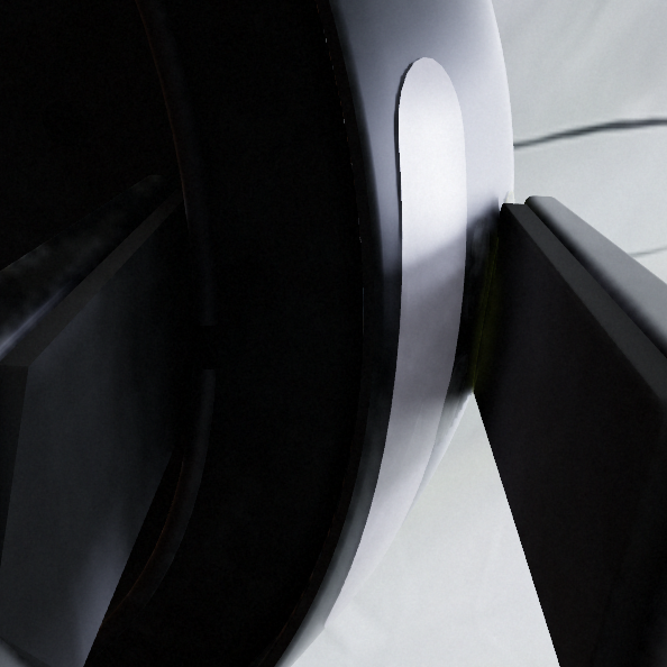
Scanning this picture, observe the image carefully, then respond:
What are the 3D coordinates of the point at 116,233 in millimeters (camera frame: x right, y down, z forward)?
(-21, -10, 67)

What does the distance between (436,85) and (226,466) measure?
0.05 meters

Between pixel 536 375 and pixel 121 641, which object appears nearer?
pixel 536 375

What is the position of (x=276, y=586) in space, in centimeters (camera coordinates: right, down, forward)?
(-0.7, 3.0, 8.3)

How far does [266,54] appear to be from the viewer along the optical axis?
62 mm

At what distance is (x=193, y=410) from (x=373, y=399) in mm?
22

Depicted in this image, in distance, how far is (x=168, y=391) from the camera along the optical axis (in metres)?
0.08

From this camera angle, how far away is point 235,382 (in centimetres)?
7.5

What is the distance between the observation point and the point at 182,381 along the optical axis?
0.286 ft

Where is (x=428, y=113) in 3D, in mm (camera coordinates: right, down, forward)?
(9, -21, 65)

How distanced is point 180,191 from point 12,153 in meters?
0.16

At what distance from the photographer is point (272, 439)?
0.248ft

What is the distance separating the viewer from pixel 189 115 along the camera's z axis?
67 millimetres

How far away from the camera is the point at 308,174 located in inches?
2.53

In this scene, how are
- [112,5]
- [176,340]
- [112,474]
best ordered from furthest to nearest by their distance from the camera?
[112,5]
[176,340]
[112,474]

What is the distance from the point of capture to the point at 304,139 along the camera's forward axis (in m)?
0.06

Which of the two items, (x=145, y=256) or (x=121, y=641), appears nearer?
(x=145, y=256)

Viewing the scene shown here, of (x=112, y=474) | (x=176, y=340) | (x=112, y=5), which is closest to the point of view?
(x=112, y=474)

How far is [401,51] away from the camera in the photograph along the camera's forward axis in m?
0.06

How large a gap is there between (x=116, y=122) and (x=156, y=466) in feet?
0.51

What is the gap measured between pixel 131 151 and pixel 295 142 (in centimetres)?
15.6

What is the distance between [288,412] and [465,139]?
35 millimetres
